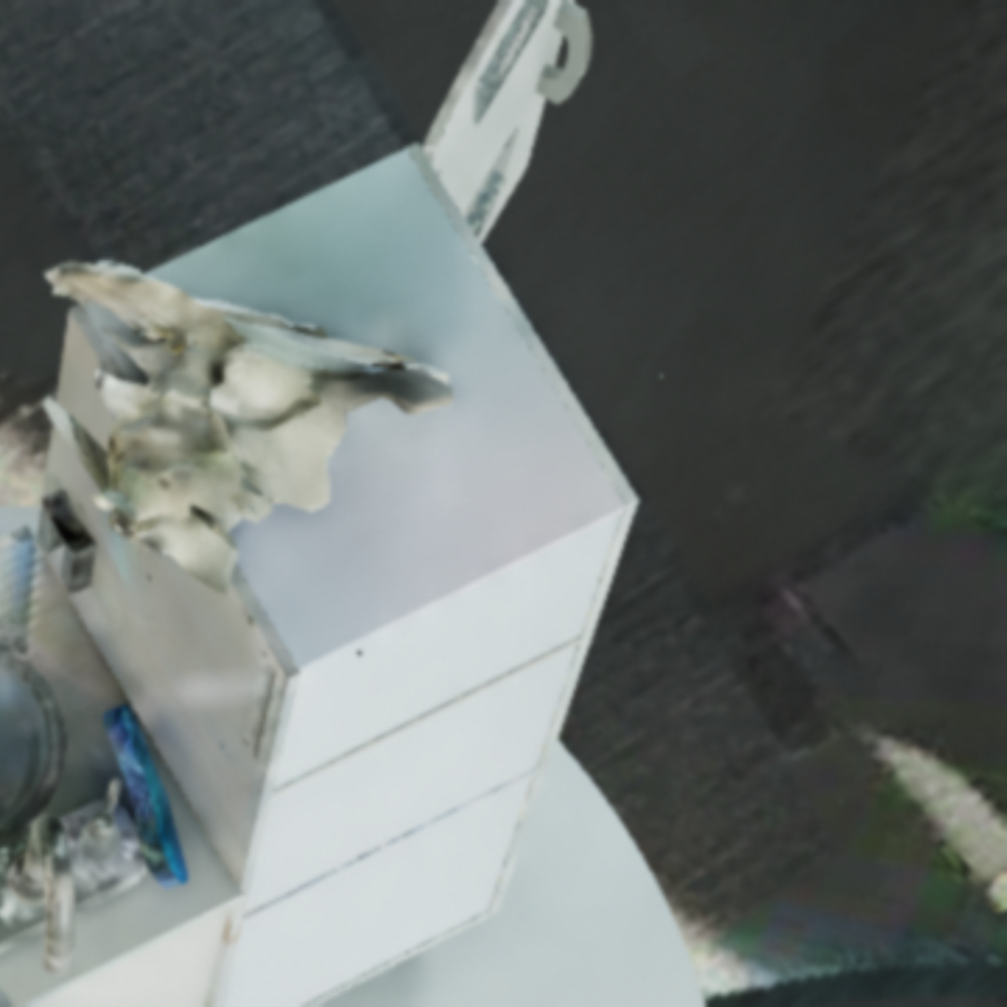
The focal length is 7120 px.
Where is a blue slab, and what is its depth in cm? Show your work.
Position in the image: (158, 840)
Edges: (119, 705), (172, 886)
Size in the image = √((172 - 119)² + (886 - 705)²) = 189 px
Real size ≈ 12.5 cm
Depth = focal length × real size / size in the image = 7120 × 12.5 / 189 = 470.9 cm
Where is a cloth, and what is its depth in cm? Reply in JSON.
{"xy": [286, 384], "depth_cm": 441.7}
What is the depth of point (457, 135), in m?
4.621
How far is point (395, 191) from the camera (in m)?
4.548
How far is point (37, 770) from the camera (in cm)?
480.5
